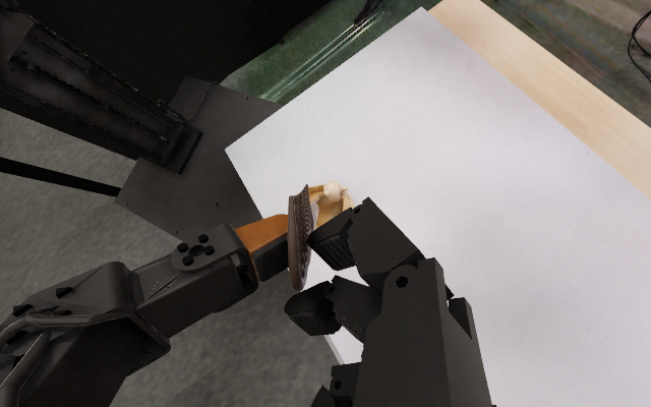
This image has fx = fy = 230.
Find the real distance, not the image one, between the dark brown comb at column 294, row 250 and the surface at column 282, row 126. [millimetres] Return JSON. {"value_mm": 419}
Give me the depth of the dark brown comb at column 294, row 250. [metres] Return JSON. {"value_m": 0.095}
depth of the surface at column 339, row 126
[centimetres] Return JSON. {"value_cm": 44.1}
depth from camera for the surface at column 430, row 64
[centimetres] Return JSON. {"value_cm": 43.0}
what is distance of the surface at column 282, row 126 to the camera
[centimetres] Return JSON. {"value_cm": 46.7}
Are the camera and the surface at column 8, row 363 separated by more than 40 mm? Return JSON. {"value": true}
